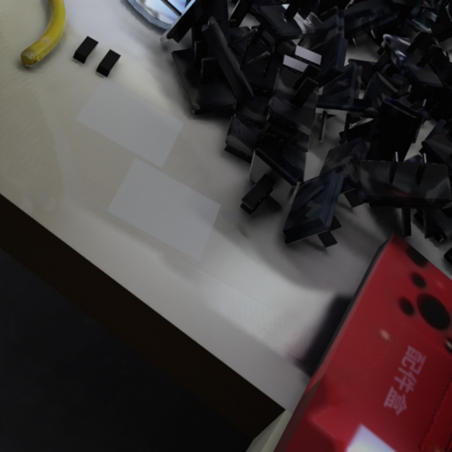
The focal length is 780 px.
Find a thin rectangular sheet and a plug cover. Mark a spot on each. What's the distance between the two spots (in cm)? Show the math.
Thin rectangular sheet: at (150, 142), depth ≈ 34.5 cm
Plug cover: at (291, 23), depth ≈ 41.8 cm
Gap in the image plane ≈ 9.9 cm
Depth gap = 41.8 − 34.5 = 7.3 cm
Total distance = √(gap in the image plane² + depth gap²) = √(9.9² + 7.3²) = 12.3 cm
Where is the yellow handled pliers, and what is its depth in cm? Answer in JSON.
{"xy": [37, 47], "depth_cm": 34.2}
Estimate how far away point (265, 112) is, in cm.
39.0
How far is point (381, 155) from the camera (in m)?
0.40
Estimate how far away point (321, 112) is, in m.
0.42
